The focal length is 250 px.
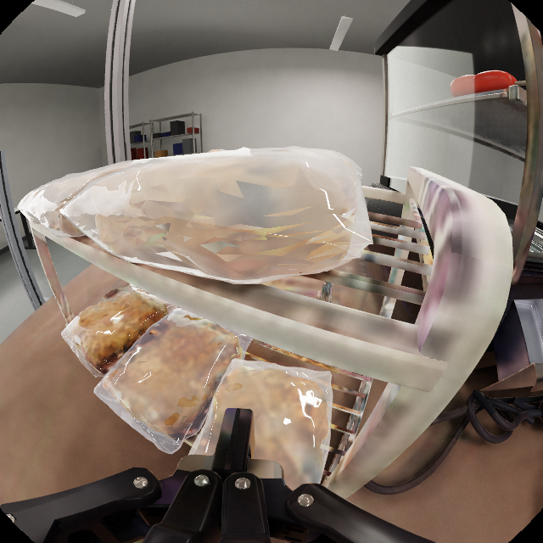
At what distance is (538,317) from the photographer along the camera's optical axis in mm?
173

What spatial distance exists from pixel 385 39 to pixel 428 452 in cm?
53.8

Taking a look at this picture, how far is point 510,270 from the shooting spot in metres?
0.024

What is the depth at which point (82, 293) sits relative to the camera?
1.077ft

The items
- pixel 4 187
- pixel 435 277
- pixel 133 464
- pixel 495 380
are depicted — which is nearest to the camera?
pixel 435 277

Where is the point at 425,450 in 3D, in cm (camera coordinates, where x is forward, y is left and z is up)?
(13.1, -12.0, -14.0)

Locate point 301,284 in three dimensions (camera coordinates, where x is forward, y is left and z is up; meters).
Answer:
(0.357, -0.044, -0.019)

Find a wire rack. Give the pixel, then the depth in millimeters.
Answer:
(462,270), 27 millimeters

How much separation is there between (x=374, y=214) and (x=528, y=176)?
138 mm

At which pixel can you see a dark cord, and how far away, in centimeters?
(432,469), 11.0 centimeters

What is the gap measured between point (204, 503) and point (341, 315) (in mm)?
63

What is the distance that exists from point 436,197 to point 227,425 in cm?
10.1

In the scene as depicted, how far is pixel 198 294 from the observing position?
0.052 meters

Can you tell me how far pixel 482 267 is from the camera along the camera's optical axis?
26mm

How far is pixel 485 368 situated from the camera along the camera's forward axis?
0.189m

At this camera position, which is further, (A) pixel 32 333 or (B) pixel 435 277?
(A) pixel 32 333

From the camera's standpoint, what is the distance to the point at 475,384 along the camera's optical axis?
0.175 m

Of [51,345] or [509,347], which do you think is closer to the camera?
[509,347]

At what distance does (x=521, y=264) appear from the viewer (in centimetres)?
12.1
